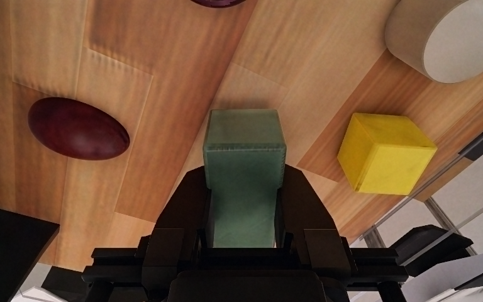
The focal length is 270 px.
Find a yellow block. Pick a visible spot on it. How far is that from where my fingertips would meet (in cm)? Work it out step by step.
Where the fingertips would meet: pixel (243, 181), depth ≈ 12.3 cm
Yellow block: pixel (385, 159), depth ≈ 11.9 cm
Ahead = object depth - fingertip depth = 11.9 - 12.3 = -0.4 cm
Right of the fingertips ≈ 6.3 cm
Down from the fingertips ≈ -1.0 cm
Straight-line distance = sqrt(ahead^2 + right^2 + down^2) = sqrt((-0.4)^2 + 6.3^2 + (-1.0)^2) = 6.4 cm
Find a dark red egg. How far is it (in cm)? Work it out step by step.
Location: (72, 119)
Opposite edges: (69, 157), (87, 103)
Apparent size = sqrt((87 - 69)^2 + (157 - 103)^2) = 57 px
Physical size ≈ 2.8 cm
Depth = focal length * physical size / apparent size = 270 * 2.8 / 57 = 13.3 cm
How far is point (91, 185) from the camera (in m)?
0.166
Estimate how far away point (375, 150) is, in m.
0.116
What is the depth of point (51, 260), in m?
0.213
